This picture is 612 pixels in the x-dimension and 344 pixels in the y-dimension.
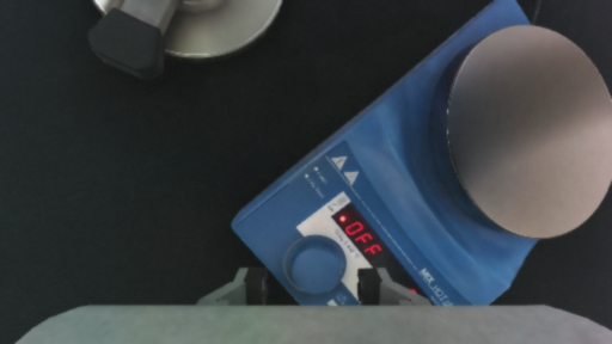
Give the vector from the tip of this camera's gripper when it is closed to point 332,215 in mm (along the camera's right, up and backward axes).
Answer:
(14, 31, -29)

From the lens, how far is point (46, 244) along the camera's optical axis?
0.664 feet

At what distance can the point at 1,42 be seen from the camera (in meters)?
0.199

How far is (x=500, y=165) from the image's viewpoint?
0.618 ft

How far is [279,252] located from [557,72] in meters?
0.220

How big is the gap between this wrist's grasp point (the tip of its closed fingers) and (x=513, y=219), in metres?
0.131

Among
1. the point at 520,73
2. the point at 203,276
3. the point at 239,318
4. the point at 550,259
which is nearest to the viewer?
the point at 239,318

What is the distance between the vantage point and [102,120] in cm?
21.2

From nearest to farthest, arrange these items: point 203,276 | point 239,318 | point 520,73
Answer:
point 239,318 → point 520,73 → point 203,276

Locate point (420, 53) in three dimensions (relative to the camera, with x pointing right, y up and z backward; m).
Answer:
(0.102, 0.106, -0.271)

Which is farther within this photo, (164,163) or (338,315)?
(164,163)

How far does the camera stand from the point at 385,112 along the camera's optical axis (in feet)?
0.636

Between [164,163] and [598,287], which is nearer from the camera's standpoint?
[164,163]

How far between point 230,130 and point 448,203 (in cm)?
16.7

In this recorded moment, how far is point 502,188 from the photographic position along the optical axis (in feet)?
0.618

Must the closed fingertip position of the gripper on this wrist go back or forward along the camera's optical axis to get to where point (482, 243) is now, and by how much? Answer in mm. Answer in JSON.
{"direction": "forward", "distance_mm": 45}

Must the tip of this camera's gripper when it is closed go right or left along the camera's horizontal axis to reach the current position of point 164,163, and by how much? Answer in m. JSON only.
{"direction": "left", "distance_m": 0.106}

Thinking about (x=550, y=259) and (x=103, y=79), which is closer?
(x=103, y=79)

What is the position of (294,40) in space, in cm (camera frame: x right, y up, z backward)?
(-0.9, 10.7, -24.5)

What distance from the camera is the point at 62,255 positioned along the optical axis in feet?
0.670

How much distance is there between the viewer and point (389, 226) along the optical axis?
20.0cm

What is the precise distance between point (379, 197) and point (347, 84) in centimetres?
10.8

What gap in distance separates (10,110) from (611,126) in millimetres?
406

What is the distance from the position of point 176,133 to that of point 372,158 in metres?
0.142

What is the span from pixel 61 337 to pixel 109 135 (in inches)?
5.87

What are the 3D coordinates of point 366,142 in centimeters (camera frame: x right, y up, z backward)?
(3.8, 1.8, -19.0)

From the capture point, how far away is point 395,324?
10.6 cm
